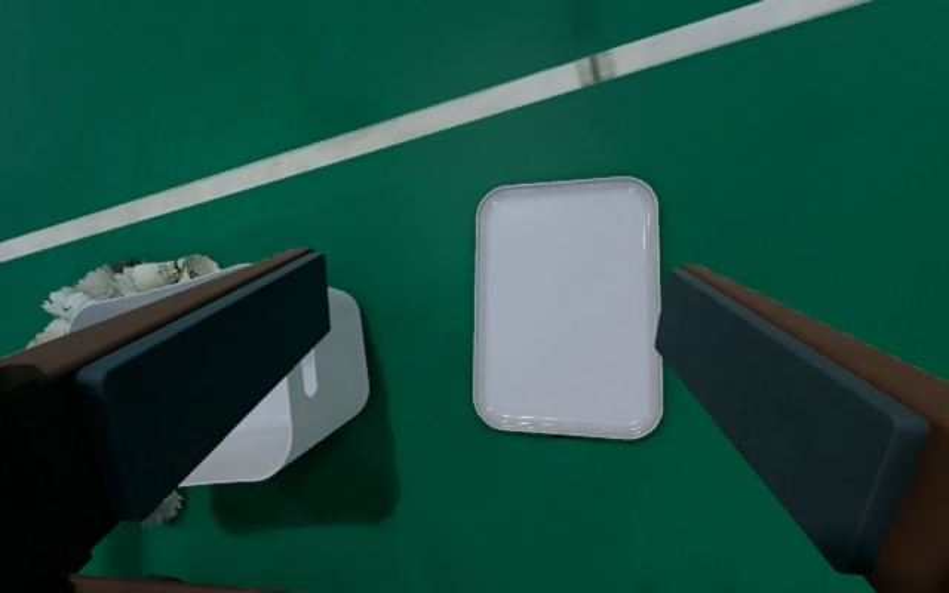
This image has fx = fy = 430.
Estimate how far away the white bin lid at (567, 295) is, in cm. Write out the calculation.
Real size ≈ 33.9 cm
Endpoints: (567, 180), (567, 434)
Apparent size = 434 − 180 = 254 px
Distance from the camera = focal length × real size ÷ apparent size = 430 × 33.9 ÷ 254 = 57.4 cm
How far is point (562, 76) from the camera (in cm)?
62.1
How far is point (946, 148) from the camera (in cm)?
49.1
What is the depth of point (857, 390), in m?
0.046
